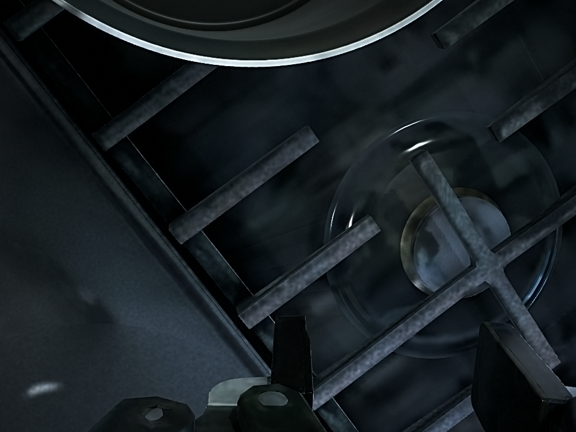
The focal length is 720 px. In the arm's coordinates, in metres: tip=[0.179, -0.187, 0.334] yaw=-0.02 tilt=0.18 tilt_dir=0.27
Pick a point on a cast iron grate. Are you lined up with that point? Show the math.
Cast iron grate: at (38, 44)
Where the gripper would land: (239, 183)
Gap right in the image ≈ -0.101 m
Gap up in the image ≈ 0.070 m
Image right, in the arm's axes = (cos(yaw), sin(yaw)) = (cos(-0.02), sin(-0.02)) = (1.000, -0.020)
Image up, in the arm's axes = (-sin(yaw), cos(yaw)) = (0.020, 1.000)
Move = gap right · image right + gap up · image up = -0.101 · (1.000, -0.020) + 0.070 · (0.020, 1.000) = (-0.100, 0.072) m
New position = tip + move = (0.179, -0.187) + (-0.100, 0.072) = (0.079, -0.115) m
Length of the move = √((-0.100)² + 0.072²) = 0.123 m
Lined up (within 0.02 m)? 0.123 ≥ 0.02, so no
